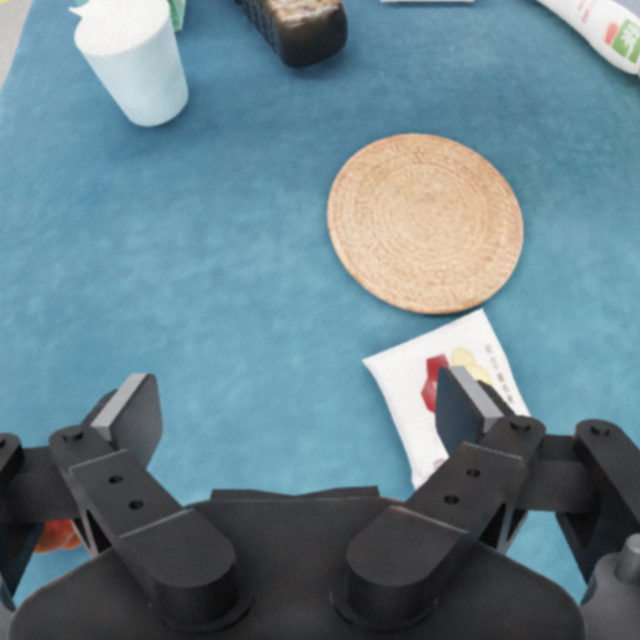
| sensor-to-spot at pixel (482, 277) distance (inches) | 13.7 |
| sensor-to-light blue cup @ (162, 98) distance (inches) | 15.5 |
| sensor-to-dark drink bottle @ (295, 11) distance (inches) | 14.8 |
| sensor-to-round woven coaster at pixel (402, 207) distance (inches) | 14.7 |
| sensor-to-spot at pixel (126, 99) distance (inches) | 15.1 |
